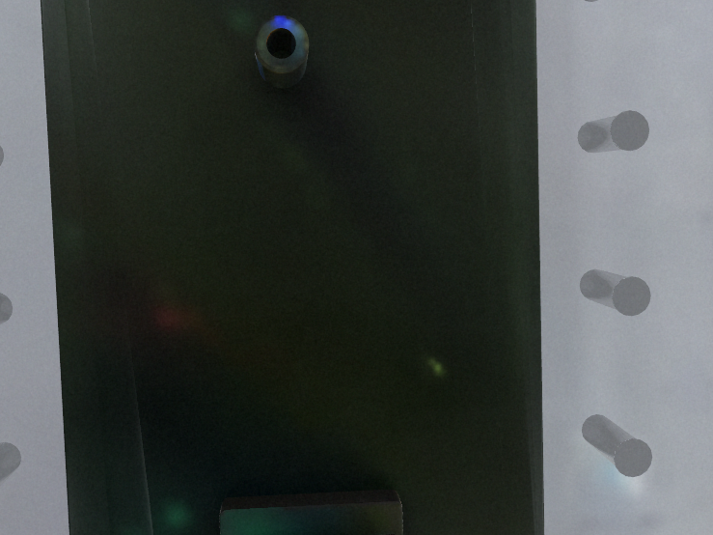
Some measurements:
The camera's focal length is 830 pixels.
The depth of the spot at (287, 145) is 0.117 metres.
The camera is separated from the spot at (334, 90) by 0.117 metres.
A straight line from the spot at (276, 209) to the spot at (522, 480) would be 0.054 metres long.
Measured from the camera, the spot at (522, 480) is 0.125 metres away.
The spot at (366, 362) lies at a distance from the spot at (287, 145) of about 0.033 metres.
The distance between the lens and the spot at (425, 512) is 0.124 metres.
